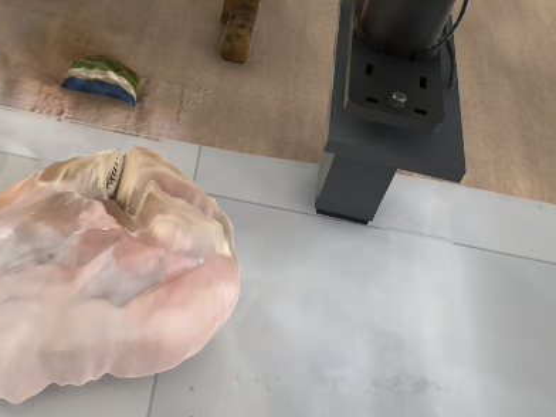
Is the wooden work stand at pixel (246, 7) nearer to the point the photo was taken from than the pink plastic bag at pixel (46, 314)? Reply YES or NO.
NO

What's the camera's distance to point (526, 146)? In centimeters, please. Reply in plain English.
By my estimate, point (526, 146) is 84 cm from the camera.

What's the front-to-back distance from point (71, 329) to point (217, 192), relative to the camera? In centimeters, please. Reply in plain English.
The range offset of point (217, 192) beyond point (71, 329) is 25 cm.

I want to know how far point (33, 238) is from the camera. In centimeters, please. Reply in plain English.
The z-distance from the camera to point (33, 238) is 49 cm.

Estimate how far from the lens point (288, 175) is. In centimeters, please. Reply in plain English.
Looking through the camera, point (288, 175) is about 74 cm away.

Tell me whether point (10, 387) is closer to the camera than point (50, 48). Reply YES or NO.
YES

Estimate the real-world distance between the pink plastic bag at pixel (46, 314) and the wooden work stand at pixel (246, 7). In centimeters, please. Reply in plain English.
The distance from the pink plastic bag at pixel (46, 314) to the wooden work stand at pixel (246, 7) is 52 cm.

